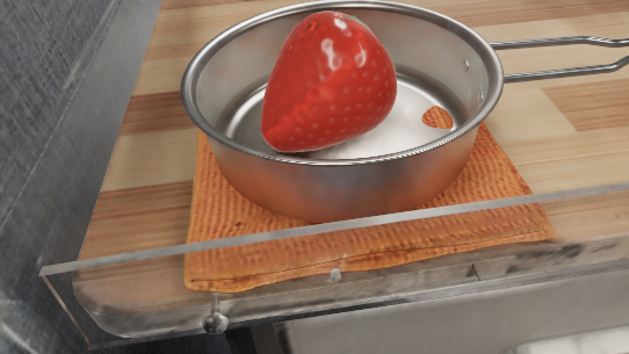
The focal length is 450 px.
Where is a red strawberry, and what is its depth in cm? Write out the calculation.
Pixel: (332, 95)
Edge pixels: (328, 10), (328, 147)
Apparent span = 147 − 10 = 137 px
Real span ≈ 4.0 cm
Depth = focal length × real span ÷ apparent span = 450 × 4.0 ÷ 137 = 13.1 cm
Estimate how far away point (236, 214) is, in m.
0.134
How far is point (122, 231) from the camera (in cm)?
14.2
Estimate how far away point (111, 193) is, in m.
0.154
